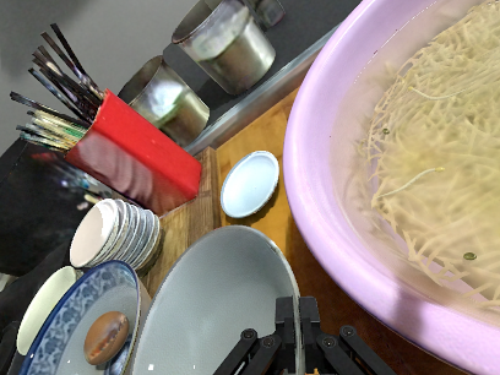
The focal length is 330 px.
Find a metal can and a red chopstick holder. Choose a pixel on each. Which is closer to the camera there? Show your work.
Metal can: at (223, 54), depth ≈ 49.3 cm
Red chopstick holder: at (159, 163), depth ≈ 44.3 cm
Depths: 44.3 < 49.3
Closer to the camera: red chopstick holder
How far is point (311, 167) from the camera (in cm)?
24.3
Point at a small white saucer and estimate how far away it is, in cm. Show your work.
Position in the image: (249, 189)
Edges: (233, 218), (266, 151)
Size in the image = √((266 − 233)² + (218 − 151)²) = 75 px
Real size ≈ 9.6 cm
Distance = focal length × real size ÷ size in the image = 330 × 9.6 ÷ 75 = 42.2 cm
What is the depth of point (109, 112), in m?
0.403
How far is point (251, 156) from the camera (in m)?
0.443
